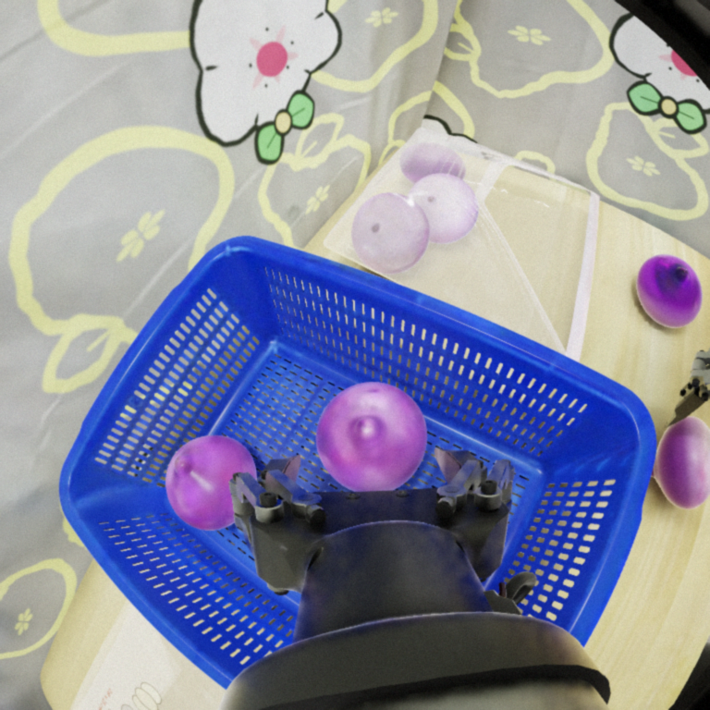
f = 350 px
Input: Checking: how far is the blue plastic basket seen at (625, 452) from my camera right now?
Output: approx. 6.2 in
Input: How far away does the onion seen at (372, 439) sit from the point where this was shot?
Output: approx. 8.4 in
Input: Depth order question: does pixel (122, 365) come after pixel (245, 294) going away from the camera?
Output: no
Input: Determine whether pixel (261, 91) is located at a distance greater than 6 in from the camera.
Output: yes
Input: Which is farther out, pixel (229, 45) or pixel (644, 124)?
Output: pixel (644, 124)
